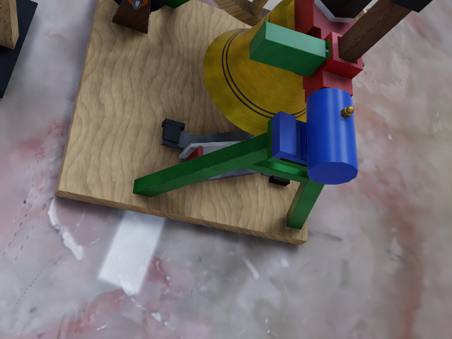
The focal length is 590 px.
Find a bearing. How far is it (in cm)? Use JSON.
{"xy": [323, 127], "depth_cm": 31.2}
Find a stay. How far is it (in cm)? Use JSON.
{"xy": [364, 34], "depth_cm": 30.9}
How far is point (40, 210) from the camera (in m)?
0.365
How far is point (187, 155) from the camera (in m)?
0.412
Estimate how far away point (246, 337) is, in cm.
39.8
